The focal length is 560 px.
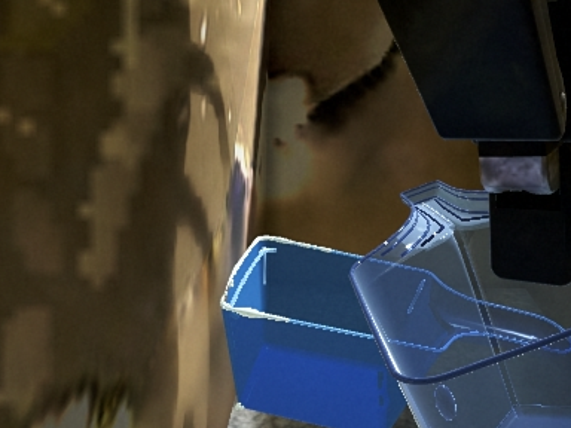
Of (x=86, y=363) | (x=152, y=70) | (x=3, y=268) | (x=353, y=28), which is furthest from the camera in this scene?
(x=353, y=28)

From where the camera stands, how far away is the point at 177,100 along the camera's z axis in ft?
0.42

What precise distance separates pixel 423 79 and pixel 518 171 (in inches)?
1.39

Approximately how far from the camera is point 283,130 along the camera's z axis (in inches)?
11.40

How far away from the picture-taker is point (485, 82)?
10.2 cm

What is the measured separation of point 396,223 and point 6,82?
0.25m

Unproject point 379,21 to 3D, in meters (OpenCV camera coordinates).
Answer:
(0.046, -0.095, 0.265)

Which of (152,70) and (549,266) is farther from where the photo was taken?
(549,266)

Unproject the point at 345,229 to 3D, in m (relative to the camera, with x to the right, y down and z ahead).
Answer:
(0.033, 0.008, 0.303)

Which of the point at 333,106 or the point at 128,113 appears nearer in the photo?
the point at 128,113

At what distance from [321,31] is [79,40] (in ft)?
0.67

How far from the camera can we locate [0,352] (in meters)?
0.07

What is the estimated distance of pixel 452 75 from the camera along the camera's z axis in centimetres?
10.4

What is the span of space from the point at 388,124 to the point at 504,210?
14.7 centimetres

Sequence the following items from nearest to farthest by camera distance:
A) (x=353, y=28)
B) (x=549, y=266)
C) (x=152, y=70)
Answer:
(x=152, y=70) → (x=549, y=266) → (x=353, y=28)

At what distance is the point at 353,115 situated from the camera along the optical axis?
0.28 m

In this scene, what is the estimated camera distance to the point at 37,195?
76 mm

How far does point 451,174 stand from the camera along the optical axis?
28.6 cm

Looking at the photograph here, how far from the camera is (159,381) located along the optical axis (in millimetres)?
126

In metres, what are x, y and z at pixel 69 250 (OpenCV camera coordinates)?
(-0.030, 0.005, 0.084)

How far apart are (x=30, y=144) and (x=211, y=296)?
10.3 centimetres

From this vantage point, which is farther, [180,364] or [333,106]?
[333,106]

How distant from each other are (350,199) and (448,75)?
194 millimetres
